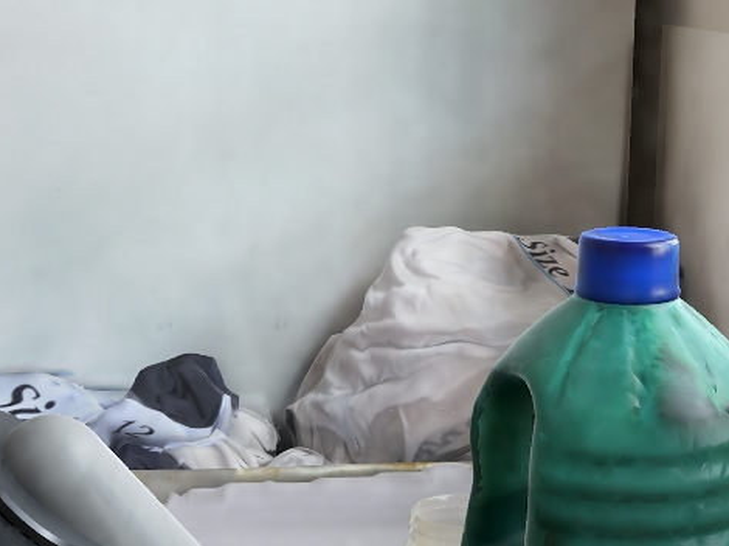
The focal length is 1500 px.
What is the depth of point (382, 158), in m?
1.155
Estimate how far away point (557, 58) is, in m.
1.158
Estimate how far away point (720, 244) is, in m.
1.053
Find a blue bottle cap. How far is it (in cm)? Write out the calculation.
Position in the image: (621, 255)
Edges: (577, 266), (677, 266)
Size in pixels = 677 - 577 = 100 px
Actual size: about 3.2 cm
Distance from the camera = focal length * actual size / size in pixels = 1500 * 3.2 / 100 = 48.0 cm
